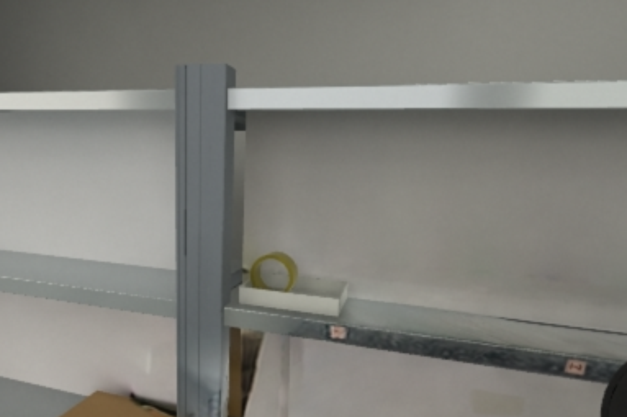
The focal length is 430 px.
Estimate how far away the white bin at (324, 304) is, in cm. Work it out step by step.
Physical span ~ 20.8 cm
Edges: (239, 287), (345, 299)
Span in pixels = sqrt((345 - 239)**2 + (299 - 287)**2) = 107 px
Depth = focal length * physical span / span in pixels = 430 * 20.8 / 107 = 83.6 cm
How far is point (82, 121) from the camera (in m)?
1.062
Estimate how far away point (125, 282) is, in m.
0.975
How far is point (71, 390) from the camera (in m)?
1.251
